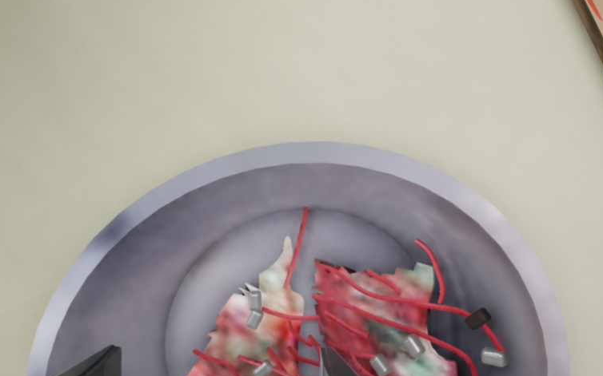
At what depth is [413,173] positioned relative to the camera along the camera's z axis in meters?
0.129

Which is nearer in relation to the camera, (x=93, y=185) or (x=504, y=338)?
(x=504, y=338)

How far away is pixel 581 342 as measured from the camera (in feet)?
0.604

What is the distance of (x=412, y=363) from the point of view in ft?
0.535

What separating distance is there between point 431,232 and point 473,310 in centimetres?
2.5

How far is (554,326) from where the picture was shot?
130 mm

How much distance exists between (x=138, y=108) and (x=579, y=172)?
0.461 feet

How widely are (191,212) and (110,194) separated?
5.3cm

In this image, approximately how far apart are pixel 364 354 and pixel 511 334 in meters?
0.043

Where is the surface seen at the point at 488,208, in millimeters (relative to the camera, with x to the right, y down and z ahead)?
(42, 5, 129)

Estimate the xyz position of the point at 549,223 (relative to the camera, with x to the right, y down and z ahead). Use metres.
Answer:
(0.078, 0.011, 0.182)

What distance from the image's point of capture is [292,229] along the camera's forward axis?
0.180 metres

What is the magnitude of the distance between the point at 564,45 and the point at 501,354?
0.097 meters

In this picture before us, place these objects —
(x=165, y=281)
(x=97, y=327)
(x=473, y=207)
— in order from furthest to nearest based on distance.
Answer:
1. (x=165, y=281)
2. (x=97, y=327)
3. (x=473, y=207)

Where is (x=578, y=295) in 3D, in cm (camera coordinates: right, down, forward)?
(8.8, 3.4, 18.3)

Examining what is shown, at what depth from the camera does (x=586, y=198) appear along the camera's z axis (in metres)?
0.181

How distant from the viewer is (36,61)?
0.182m

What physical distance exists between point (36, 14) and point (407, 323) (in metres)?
0.151

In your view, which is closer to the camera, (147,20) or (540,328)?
(540,328)

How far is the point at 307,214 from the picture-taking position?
18.0cm

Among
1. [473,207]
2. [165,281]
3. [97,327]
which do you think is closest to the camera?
[473,207]

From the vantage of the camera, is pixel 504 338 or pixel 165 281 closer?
pixel 504 338

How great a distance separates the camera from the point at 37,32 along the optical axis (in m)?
0.181
